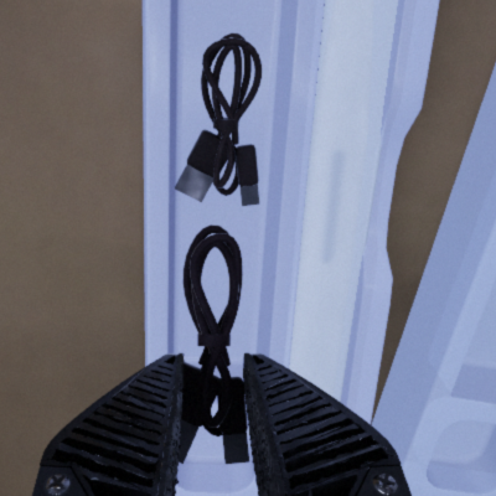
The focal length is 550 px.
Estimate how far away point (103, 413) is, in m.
0.13
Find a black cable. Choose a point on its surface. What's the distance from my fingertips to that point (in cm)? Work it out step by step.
Where the fingertips would meet: pixel (213, 363), depth ≈ 16.2 cm
Black cable: pixel (234, 443), depth ≈ 15.7 cm
Ahead = object depth - fingertip depth = 15.7 - 16.2 = -0.5 cm
Right of the fingertips ≈ 0.6 cm
Down from the fingertips ≈ 2.2 cm
Total distance = √(ahead² + right² + down²) = √((-0.5)² + 0.6² + 2.2²) = 2.3 cm
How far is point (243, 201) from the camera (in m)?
0.22
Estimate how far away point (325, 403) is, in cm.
13.1
